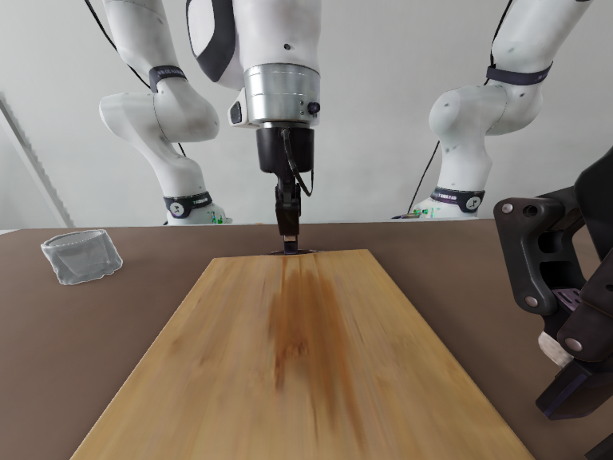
Say the depth of the whitish grey cup at pixel (97, 250). Answer in centimetres. Leave out the unit.

25.6

does the spot at pixel (349, 148) sit closer to the lens than the spot at pixel (229, 277) does
Return a boolean.

false

whats closer to the camera the spot at pixel (35, 111) or the spot at pixel (158, 434)

spot at pixel (158, 434)

How much is the distance from the spot at pixel (151, 77) to the whitish grey cup at pixel (97, 250), in centimetres? Leave out the unit.

41.2

Out of the spot at pixel (1, 47) and the spot at pixel (158, 51), which one is the farther away?

spot at pixel (1, 47)

In three-dimensional space, how far apart are the spot at pixel (229, 277) and the spot at pixel (1, 47), in centimetres? Leave out the unit.

154.3

What's the camera's distance to the spot at pixel (151, 77), in centimetres? Leave out the unit.

42.1

What distance separates the spot at pixel (35, 111) from the spot at pixel (158, 51), in centimetres? Leave out the unit.

106.2

